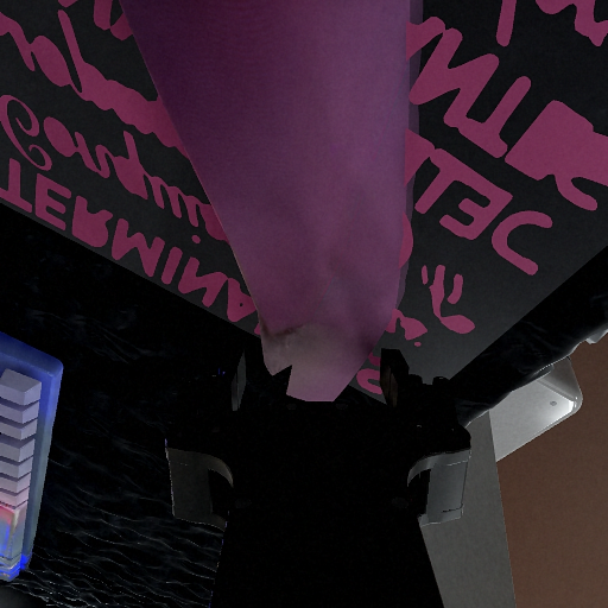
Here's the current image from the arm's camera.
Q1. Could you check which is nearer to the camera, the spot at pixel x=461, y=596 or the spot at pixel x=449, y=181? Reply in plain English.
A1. The spot at pixel x=449, y=181 is closest.

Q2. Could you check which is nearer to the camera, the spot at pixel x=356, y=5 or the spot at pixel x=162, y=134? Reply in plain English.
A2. The spot at pixel x=356, y=5 is closest.

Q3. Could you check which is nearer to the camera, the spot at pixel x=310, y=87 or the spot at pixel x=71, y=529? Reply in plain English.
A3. The spot at pixel x=310, y=87 is closest.

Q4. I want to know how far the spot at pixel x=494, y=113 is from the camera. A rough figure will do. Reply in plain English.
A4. 5 in or so.

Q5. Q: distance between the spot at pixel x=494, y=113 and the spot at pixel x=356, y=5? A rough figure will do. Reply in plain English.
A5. The distance is about 2 in.

